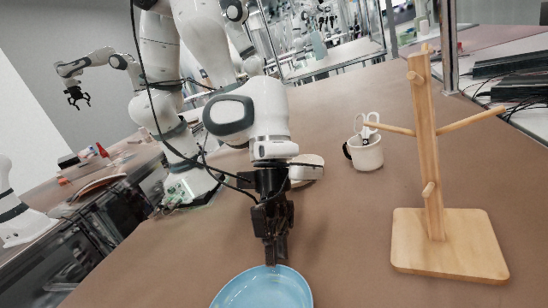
For this image, determine the depth of the white-handled scissors at (365, 135). (in centimetres) Use a full sentence.
=> The range from the camera to the white-handled scissors at (365, 135) is 76.3 centimeters.
Need to know how much deeper the white mug at (368, 158) is than pixel (447, 231). (in centimetres) Tell me briefly.
=> Depth-wise, the white mug at (368, 158) exceeds pixel (447, 231) by 25.3 centimeters.
Give me the depth of the wooden mug rack at (450, 239). (in centimetres) Use a full sentence.
=> The z-distance from the camera to the wooden mug rack at (450, 239) is 45.0 centimeters.
Let me know whether pixel (542, 243) is farther from the camera than 80 centimeters.
=> no
does pixel (150, 295) sit closer to the lens than pixel (384, 109) does
=> yes
I need to know which is nearer the camera, pixel (437, 175) or pixel (176, 33). Use a full sentence.
=> The nearer to the camera, of pixel (437, 175) and pixel (176, 33), is pixel (437, 175).
Tell me the distance from the camera to pixel (350, 194). (in centimetres) Use a full sentence.
=> The estimated depth of pixel (350, 194) from the camera is 67.6 centimeters.
